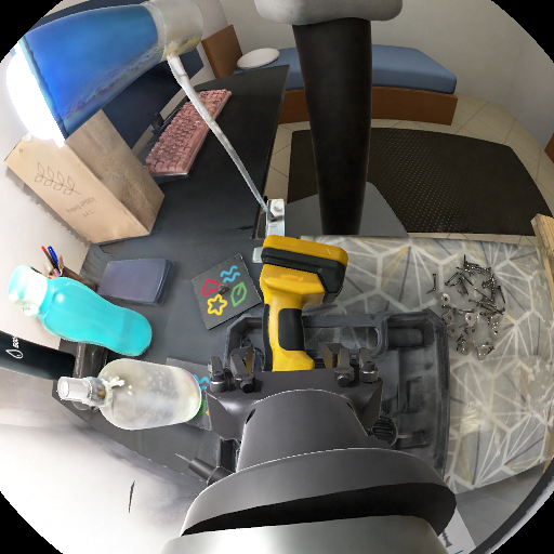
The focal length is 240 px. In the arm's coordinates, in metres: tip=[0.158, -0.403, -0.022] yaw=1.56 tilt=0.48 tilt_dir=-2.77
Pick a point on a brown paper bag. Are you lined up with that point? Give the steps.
Brown paper bag: at (109, 177)
Going straight down, the gripper lands at: (289, 348)
Error right in the image: about -0.258 m
Error up in the image: about 0.253 m
Image right, in the arm's axes = (cos(yaw), sin(yaw)) = (cos(1.56), sin(1.56)) = (0.011, 1.000)
Image up, in the arm's axes = (-sin(yaw), cos(yaw)) = (-1.000, 0.011)
Move = error right * image right + error up * image up = -0.258 * (0.011, 1.000) + 0.253 * (-1.000, 0.011) = (-0.256, -0.255) m
Goal = tip + move = (0.158, -0.403) + (-0.256, -0.255) = (-0.098, -0.658) m
Distance to move = sqrt((-0.256)^2 + (-0.255)^2) = 0.361 m
Lined up (within 0.02 m)? 0.361 >= 0.02, so no
